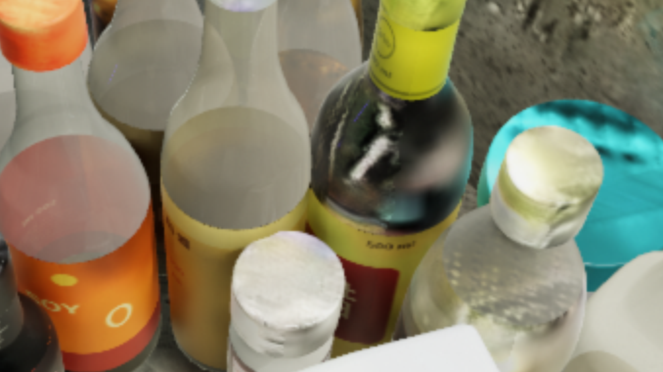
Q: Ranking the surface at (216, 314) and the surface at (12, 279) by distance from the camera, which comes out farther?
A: the surface at (216, 314)
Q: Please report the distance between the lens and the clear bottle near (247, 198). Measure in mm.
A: about 445 millimeters
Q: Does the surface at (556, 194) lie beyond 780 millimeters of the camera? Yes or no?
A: no
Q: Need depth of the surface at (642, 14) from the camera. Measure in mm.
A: about 480 millimeters
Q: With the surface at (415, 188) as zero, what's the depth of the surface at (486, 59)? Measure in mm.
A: about 133 millimeters
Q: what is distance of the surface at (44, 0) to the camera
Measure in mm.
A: about 380 millimeters
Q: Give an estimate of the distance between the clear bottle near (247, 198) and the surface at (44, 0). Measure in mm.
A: about 113 millimeters
